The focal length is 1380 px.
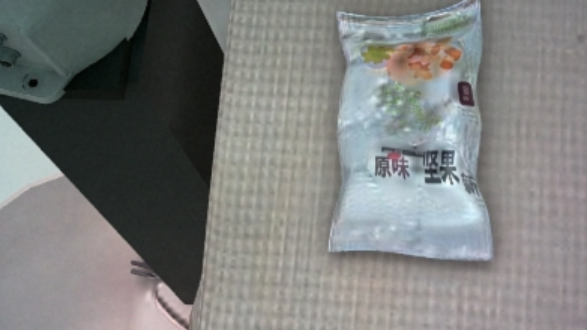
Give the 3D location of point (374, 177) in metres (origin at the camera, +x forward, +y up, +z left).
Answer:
(1.011, -0.009, -0.059)

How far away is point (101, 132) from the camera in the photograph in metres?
1.217

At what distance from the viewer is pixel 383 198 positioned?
39.85 inches

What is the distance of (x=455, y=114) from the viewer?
1017 millimetres

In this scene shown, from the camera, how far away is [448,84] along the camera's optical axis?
1.026m

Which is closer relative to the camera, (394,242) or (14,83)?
(394,242)

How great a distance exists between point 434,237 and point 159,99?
0.945 ft

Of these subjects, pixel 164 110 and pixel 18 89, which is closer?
pixel 18 89

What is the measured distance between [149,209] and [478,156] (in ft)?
1.606

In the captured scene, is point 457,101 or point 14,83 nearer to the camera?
point 457,101

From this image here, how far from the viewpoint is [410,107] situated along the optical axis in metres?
1.022

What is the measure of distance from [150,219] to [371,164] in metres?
0.488

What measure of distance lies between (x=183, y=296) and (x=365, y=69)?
77.0cm

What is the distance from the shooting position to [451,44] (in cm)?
103.6

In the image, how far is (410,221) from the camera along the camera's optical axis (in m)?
1.010

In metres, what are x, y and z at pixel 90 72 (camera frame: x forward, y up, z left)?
(1.091, 0.073, 0.161)

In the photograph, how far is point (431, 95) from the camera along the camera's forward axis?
3.357ft
